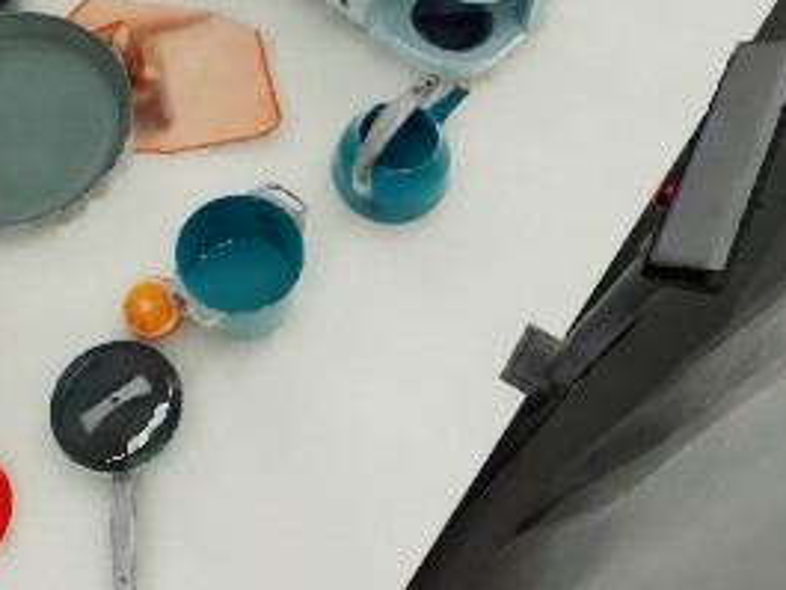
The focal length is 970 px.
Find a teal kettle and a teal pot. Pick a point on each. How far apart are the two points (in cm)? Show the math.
Teal kettle: pixel (375, 146), depth ≈ 86.0 cm
Teal pot: pixel (235, 286), depth ≈ 91.4 cm
Offset across the image ≈ 18.2 cm
Depth offset = 91.4 − 86.0 = 5.4 cm
Total distance = √(offset across the image² + depth offset²) = √(18.2² + 5.4²) = 19.0 cm
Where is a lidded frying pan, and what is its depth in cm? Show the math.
Location: (134, 422)
Opposite edges: (51, 407), (183, 407)
Apparent size = 183 − 51 = 132 px
True size ≈ 11.1 cm
Depth = focal length × true size ÷ apparent size = 970 × 11.1 ÷ 132 = 81.6 cm
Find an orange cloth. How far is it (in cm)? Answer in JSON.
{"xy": [185, 108], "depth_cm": 100.5}
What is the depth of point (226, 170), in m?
0.976
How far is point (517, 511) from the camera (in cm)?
158.4
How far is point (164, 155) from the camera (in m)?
0.982
